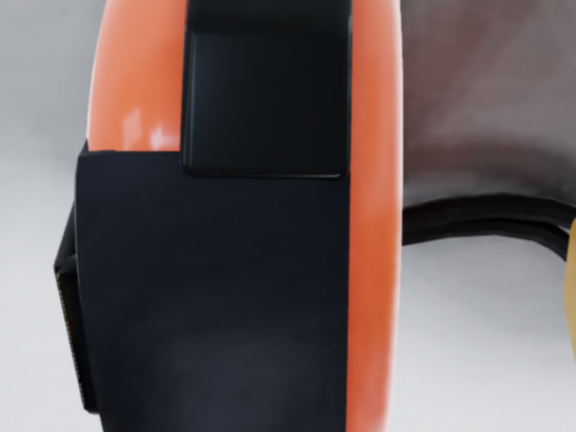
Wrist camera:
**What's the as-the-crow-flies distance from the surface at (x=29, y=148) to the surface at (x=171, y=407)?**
0.090 metres

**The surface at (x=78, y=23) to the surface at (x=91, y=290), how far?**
0.078 metres

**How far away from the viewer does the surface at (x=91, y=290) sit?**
0.120 metres

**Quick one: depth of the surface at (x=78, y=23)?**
0.185 metres

